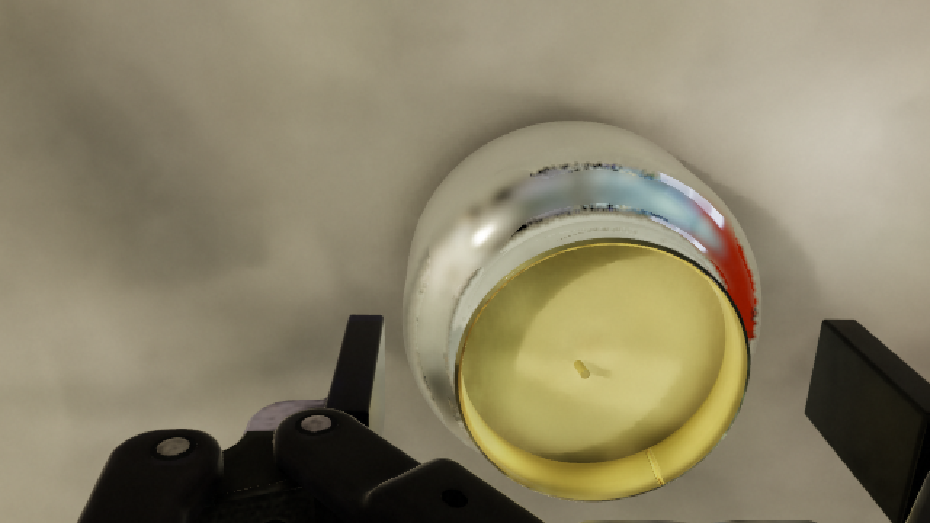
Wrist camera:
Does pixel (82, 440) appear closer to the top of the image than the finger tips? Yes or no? No
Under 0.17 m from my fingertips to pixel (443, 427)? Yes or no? Yes
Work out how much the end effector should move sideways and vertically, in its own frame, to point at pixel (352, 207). Left 0.056 m / up 0.016 m
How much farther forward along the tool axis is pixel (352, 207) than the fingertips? 0.044 m
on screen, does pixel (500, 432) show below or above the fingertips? Below
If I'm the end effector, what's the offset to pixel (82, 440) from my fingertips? Left 0.136 m / down 0.053 m / forward 0.044 m
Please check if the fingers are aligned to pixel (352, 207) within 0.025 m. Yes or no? No
